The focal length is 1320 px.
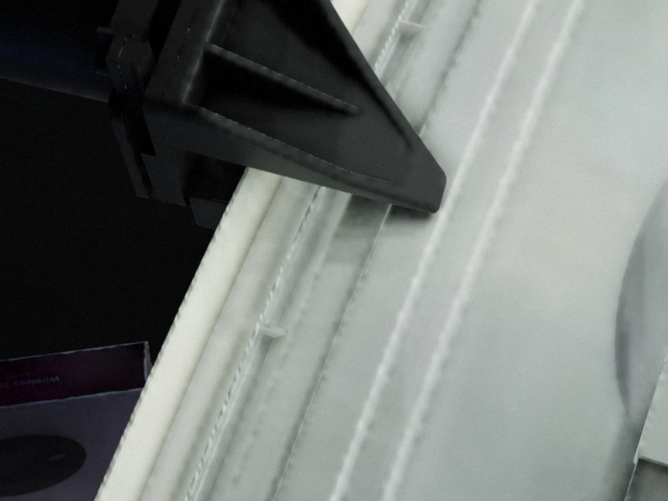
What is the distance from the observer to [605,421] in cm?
35.0

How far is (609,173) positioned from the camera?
1.265ft

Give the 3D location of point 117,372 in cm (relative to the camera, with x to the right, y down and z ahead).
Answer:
(-9.6, 5.4, 58.9)

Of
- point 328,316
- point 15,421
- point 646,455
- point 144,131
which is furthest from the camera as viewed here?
point 15,421

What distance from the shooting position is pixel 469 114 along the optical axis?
15.35 inches

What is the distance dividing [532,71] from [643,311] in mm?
85

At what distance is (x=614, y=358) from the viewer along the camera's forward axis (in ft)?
1.18

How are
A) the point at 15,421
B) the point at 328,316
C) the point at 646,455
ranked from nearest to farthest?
the point at 646,455, the point at 328,316, the point at 15,421

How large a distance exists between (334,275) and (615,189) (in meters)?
0.09

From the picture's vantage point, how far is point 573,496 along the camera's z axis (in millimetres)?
342

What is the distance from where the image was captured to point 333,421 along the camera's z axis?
349 mm

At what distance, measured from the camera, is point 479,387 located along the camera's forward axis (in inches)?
14.09

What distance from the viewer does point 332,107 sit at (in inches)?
14.98

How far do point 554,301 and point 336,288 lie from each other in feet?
0.20

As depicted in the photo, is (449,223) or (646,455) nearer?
(646,455)

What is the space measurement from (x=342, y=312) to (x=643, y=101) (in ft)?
0.37

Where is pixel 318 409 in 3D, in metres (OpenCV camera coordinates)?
(-0.004, 0.042, 0.351)

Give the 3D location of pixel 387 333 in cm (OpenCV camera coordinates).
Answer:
(1.5, 2.3, 35.9)

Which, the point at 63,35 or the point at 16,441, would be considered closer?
the point at 63,35

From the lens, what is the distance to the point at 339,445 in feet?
1.13

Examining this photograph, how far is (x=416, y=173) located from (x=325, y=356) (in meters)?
0.06

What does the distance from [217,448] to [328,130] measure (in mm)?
95

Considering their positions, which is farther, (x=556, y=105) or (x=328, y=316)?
(x=556, y=105)
